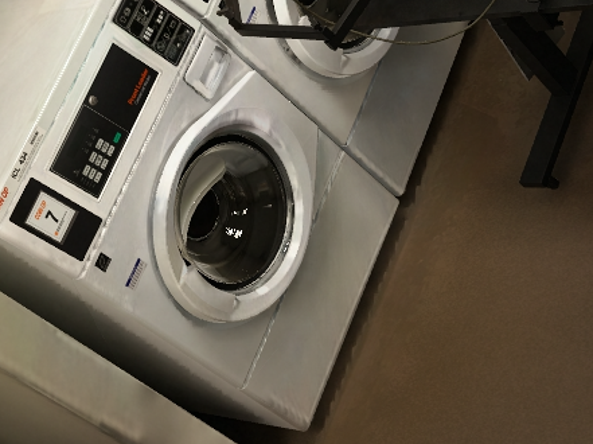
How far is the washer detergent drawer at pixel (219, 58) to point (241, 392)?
0.82 meters
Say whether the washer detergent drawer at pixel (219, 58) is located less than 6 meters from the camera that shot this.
Yes
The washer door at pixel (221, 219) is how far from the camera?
3.58 meters
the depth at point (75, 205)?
3.13 meters
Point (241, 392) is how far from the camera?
3.51 meters
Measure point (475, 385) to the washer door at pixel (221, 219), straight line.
0.75 meters
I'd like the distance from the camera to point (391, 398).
3.59 meters
